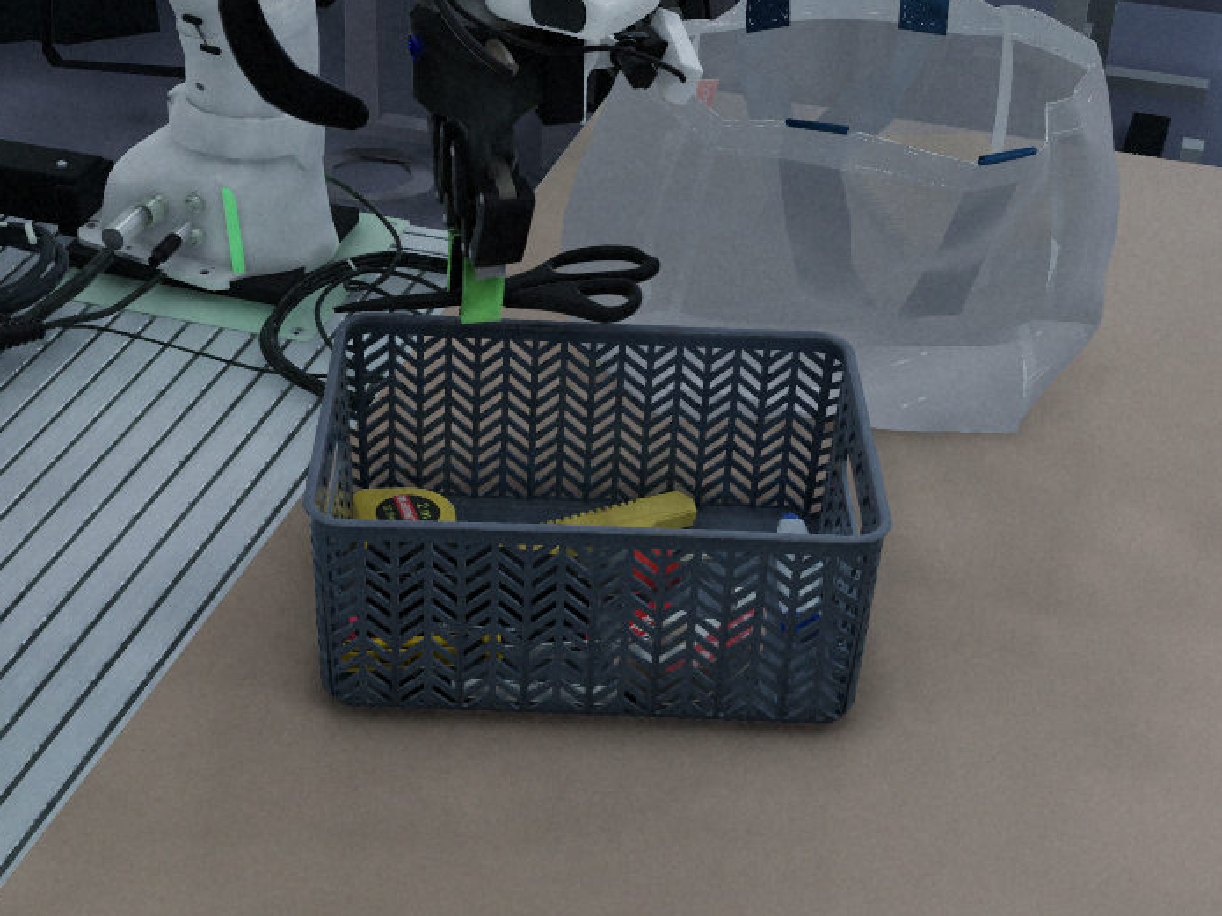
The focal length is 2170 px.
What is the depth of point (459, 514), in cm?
131.7
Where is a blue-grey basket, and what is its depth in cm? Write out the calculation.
Pixel: (785, 672)
Edge pixels: (304, 507), (889, 529)
Size in the image = √((889 - 304)² + (529 - 507)²) = 585 px
Real size ≈ 30.7 cm
Depth = focal length · real size / size in the image = 2170 · 30.7 / 585 = 113.9 cm
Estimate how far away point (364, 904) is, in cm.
103.3
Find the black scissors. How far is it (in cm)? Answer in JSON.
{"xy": [535, 287], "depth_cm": 123.3}
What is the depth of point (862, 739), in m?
1.149
